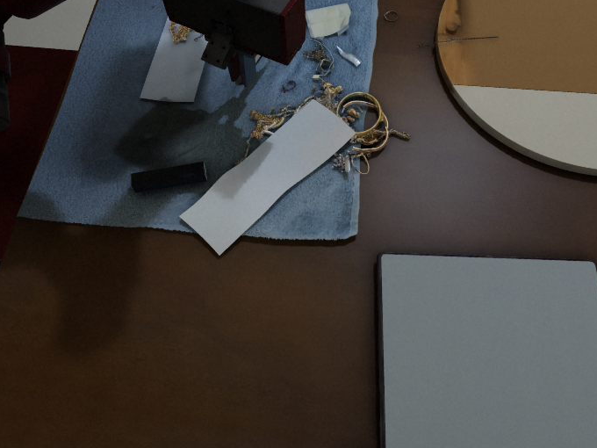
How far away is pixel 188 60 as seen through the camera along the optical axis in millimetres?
792

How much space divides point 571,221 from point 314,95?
13.25 inches

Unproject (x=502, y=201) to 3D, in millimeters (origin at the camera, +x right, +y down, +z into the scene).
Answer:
(236, -27, 704)

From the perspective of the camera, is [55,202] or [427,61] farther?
[427,61]

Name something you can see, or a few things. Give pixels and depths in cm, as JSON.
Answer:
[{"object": "black rectangular block", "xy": [156, 178], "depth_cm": 69.9}, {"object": "white paper strip", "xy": [254, 173], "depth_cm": 70.9}, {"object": "folded white wipe", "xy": [328, 17], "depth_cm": 81.3}]

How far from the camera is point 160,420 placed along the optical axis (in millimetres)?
607

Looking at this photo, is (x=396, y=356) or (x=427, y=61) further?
(x=427, y=61)

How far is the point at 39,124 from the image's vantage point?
1.267 metres

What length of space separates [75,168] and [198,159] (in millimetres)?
160

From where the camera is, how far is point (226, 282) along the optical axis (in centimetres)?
66.9

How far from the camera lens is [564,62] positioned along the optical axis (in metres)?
0.765

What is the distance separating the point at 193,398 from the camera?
0.616m

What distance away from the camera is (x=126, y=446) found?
0.597 metres

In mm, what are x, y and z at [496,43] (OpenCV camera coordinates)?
(257, -236, 781)

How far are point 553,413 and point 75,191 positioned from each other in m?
0.580

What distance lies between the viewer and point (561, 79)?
0.754 metres

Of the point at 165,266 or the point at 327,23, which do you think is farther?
the point at 327,23

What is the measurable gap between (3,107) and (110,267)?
0.215 meters
